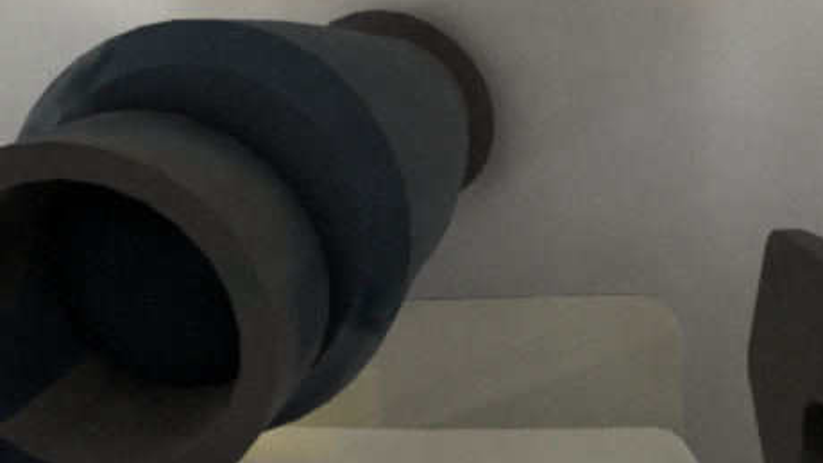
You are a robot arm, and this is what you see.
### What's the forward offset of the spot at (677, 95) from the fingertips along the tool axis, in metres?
0.171 m

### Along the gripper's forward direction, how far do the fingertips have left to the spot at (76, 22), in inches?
7.0 in

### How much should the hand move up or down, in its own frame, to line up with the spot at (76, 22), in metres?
Down 0.047 m

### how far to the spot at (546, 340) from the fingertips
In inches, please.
7.4 in

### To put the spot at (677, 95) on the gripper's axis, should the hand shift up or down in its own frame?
Down

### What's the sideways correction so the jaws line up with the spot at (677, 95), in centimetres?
Right 6.2 cm

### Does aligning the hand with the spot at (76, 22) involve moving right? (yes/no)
No

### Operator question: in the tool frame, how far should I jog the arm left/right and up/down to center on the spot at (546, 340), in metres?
Right 0.031 m, then down 0.118 m

